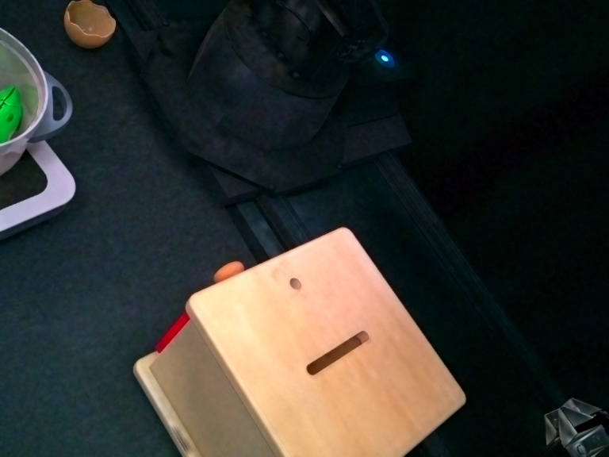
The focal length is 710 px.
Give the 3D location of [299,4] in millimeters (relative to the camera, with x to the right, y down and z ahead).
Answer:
(-4, -182, 575)

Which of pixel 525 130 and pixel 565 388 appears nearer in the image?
pixel 525 130

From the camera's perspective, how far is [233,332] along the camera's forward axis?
42.5 centimetres

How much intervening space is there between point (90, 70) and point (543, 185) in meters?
0.42

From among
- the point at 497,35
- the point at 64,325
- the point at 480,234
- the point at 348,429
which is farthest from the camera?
the point at 480,234

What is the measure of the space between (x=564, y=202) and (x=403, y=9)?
0.898 feet

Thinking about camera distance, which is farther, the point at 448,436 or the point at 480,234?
the point at 480,234

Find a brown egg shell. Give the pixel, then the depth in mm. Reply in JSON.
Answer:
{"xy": [88, 26], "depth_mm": 642}

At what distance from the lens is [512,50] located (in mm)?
649

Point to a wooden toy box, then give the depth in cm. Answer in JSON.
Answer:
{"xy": [326, 345], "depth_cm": 45.4}

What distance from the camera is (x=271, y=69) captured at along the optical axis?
1.918 feet

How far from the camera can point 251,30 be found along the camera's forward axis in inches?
23.57

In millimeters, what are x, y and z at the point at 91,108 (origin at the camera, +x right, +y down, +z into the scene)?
(-182, -103, 604)

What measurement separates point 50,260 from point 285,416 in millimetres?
218

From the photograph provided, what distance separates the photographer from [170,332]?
484 millimetres

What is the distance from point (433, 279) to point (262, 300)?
302 mm

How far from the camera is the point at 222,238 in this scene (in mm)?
600

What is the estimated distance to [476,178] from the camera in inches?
27.32

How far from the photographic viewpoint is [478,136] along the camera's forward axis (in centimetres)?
68.4
